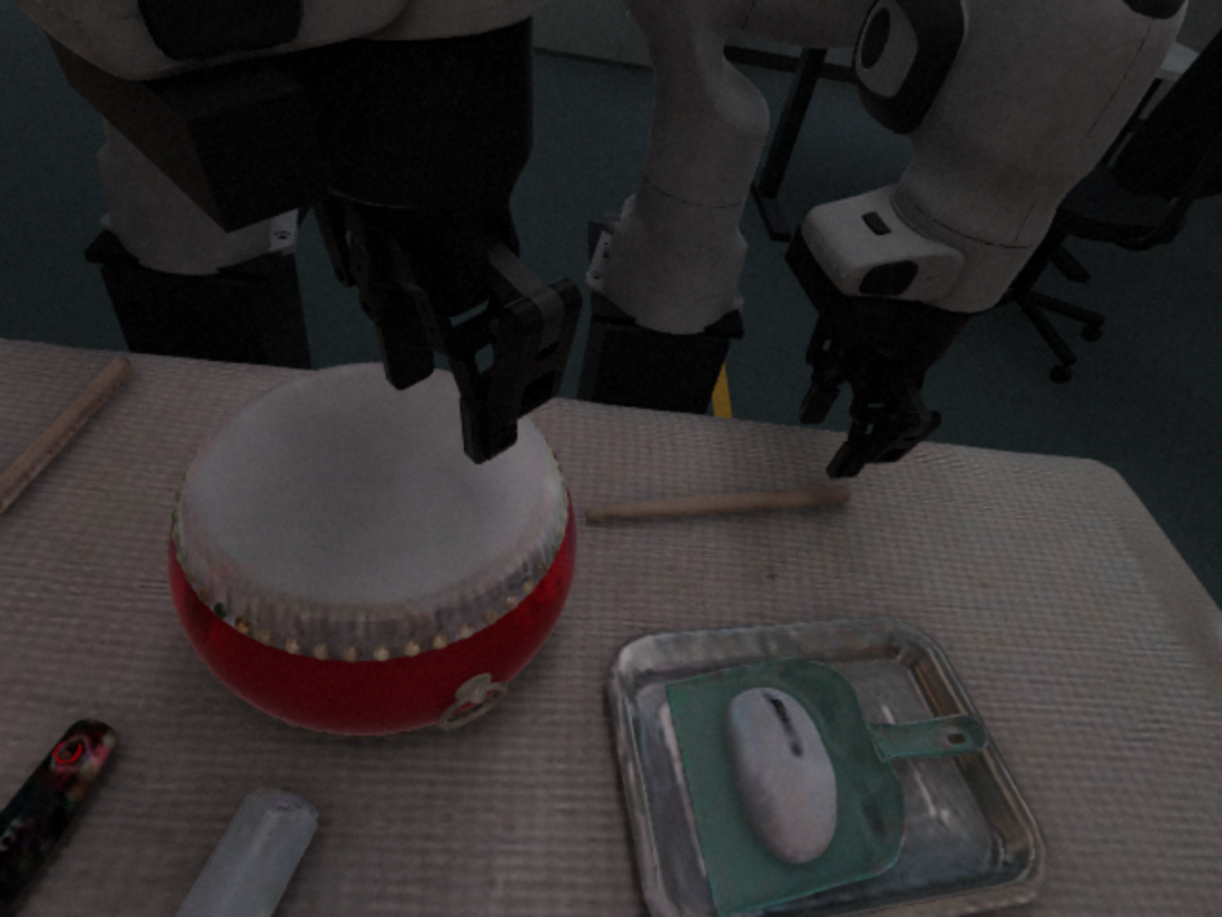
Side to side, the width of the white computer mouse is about 5.9 centimeters.
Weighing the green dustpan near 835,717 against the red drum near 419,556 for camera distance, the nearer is the red drum.
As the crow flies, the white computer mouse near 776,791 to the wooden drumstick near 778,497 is 26.2 centimeters.
